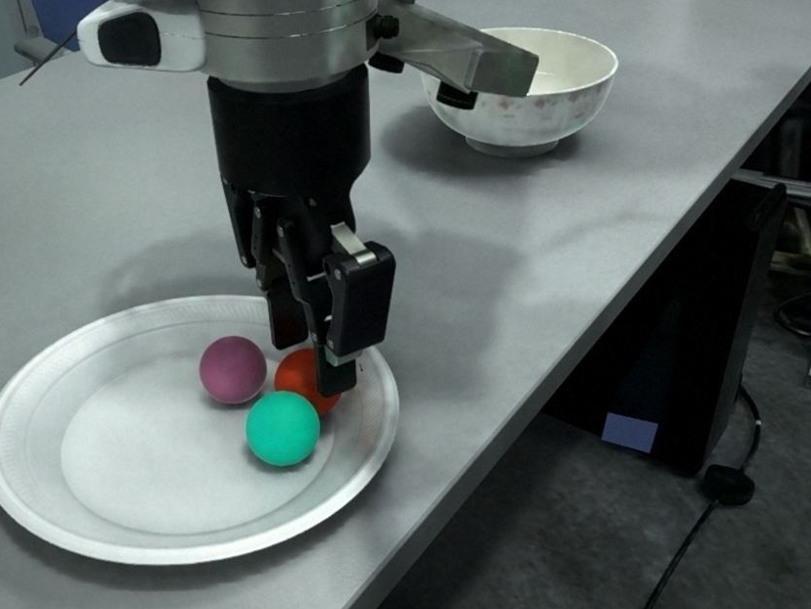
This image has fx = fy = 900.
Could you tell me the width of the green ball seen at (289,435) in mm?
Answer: 39
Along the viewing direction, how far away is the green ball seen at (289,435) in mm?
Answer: 468
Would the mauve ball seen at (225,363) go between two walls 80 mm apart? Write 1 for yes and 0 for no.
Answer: 1
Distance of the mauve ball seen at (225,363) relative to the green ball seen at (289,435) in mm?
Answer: 69
